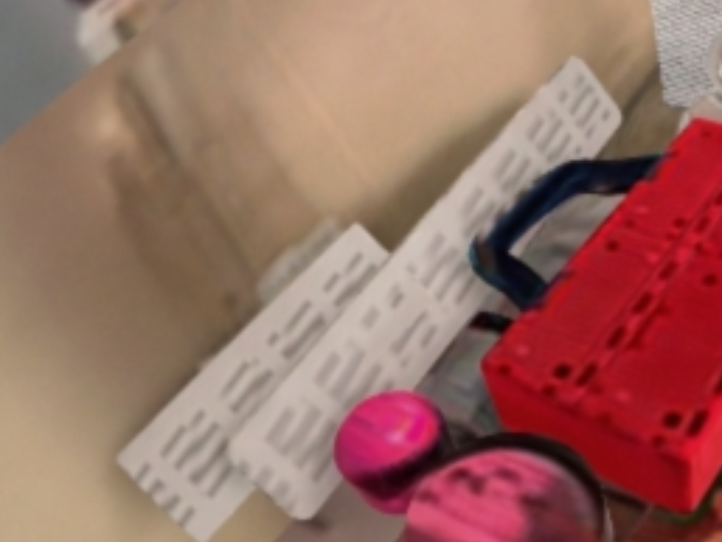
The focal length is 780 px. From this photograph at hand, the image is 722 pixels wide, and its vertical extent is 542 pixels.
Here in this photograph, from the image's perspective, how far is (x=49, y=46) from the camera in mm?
232

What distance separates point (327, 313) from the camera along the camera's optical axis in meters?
0.35

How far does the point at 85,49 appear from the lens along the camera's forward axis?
24.2 centimetres

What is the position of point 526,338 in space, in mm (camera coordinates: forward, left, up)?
(317, -68, -28)

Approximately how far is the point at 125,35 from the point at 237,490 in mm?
188

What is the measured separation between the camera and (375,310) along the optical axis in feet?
1.16

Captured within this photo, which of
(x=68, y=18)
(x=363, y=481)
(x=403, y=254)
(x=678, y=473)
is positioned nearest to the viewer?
(x=68, y=18)

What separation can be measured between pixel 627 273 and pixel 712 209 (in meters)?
0.06

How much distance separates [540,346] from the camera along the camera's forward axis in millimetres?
311

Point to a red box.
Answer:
[675,271]

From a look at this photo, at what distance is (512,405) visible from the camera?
1.054 ft

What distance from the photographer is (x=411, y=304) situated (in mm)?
358

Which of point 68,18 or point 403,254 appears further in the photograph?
point 403,254

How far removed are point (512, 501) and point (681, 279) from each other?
11.8cm

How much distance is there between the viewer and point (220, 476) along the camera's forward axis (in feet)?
1.07

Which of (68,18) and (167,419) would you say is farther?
(167,419)

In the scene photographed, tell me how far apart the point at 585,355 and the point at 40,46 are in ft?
0.75

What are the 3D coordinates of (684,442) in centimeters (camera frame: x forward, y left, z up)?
(25.7, -11.3, -6.2)
